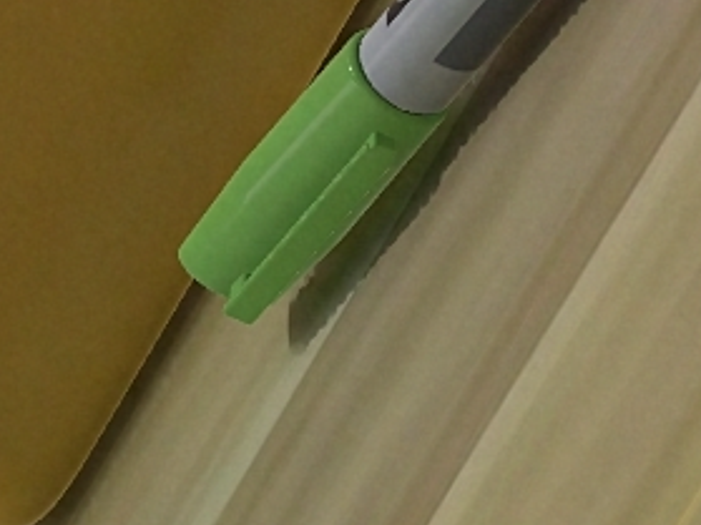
Checking the spot at pixel column 611, row 415 against the spot at pixel column 199, row 109, the farther from the camera turns out to be the spot at pixel column 199, row 109.
The distance from the spot at pixel column 508, row 405 to the spot at pixel column 511, row 6 is 2.7 inches.
Of the spot at pixel column 586, row 285 and the spot at pixel column 109, row 11, nearest the camera position is the spot at pixel column 586, row 285.
distance from the spot at pixel column 586, row 285 to the spot at pixel column 109, row 11 is roughly 6.0 inches
The distance from the camera to the spot at pixel column 508, row 405 is 19.4 inches.
